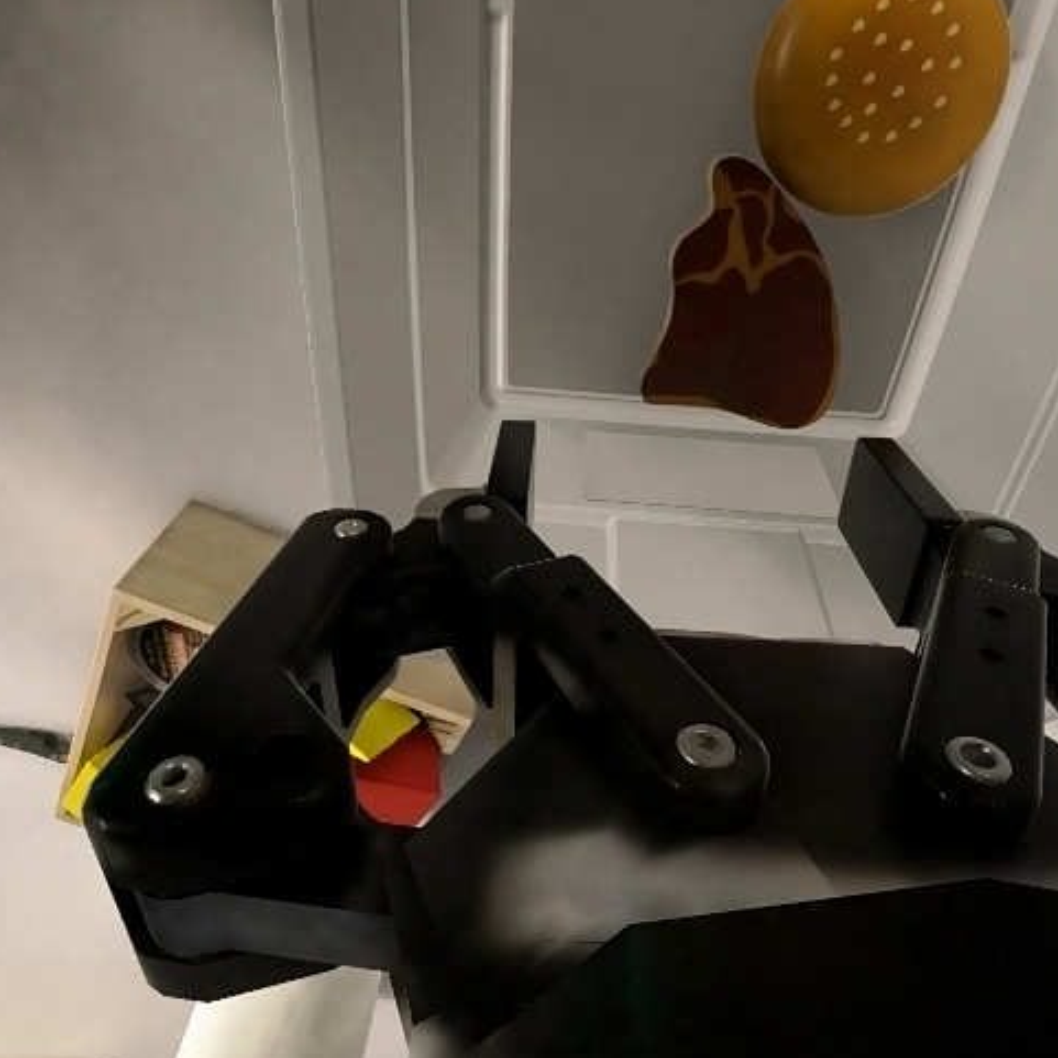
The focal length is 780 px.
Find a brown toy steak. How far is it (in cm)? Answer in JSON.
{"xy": [770, 335], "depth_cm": 25.6}
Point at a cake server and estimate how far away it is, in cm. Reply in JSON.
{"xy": [51, 746], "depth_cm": 38.4}
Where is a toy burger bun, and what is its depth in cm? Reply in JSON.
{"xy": [900, 104], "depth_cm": 21.8}
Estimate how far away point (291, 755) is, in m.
0.079
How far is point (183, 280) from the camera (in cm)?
27.1
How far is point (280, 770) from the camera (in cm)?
7.9
